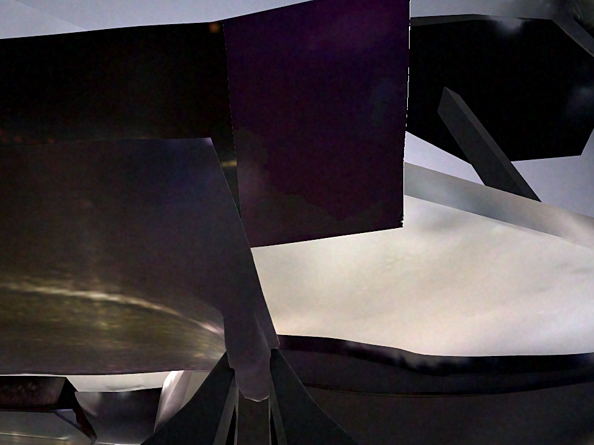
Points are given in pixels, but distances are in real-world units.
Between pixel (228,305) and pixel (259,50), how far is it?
7.0 centimeters

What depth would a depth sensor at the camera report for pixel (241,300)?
9.4 centimeters

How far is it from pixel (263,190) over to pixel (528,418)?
26.5 centimeters

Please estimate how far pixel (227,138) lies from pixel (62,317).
7.8 centimeters

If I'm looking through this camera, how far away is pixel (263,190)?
14.3 centimeters

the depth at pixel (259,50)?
10.7 centimeters

